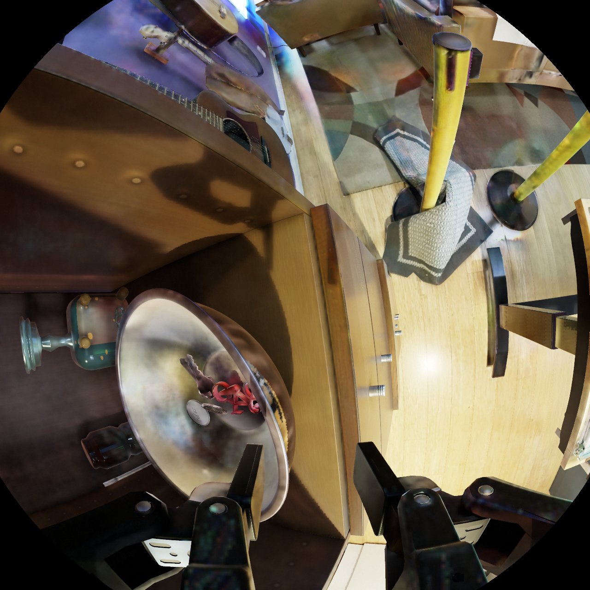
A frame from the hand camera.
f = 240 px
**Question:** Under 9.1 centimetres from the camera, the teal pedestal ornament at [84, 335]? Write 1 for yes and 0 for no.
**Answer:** 0

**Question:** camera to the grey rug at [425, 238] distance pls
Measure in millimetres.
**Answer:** Roughly 968 millimetres.

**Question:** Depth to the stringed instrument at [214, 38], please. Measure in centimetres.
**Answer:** About 48.3 centimetres from the camera.

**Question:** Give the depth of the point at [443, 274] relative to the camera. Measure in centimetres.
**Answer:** The depth is 99.0 centimetres.

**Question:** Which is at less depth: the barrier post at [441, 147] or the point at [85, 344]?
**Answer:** The point at [85, 344] sits closer.

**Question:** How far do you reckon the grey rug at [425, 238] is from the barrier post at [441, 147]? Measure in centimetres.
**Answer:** Approximately 59.1 centimetres.

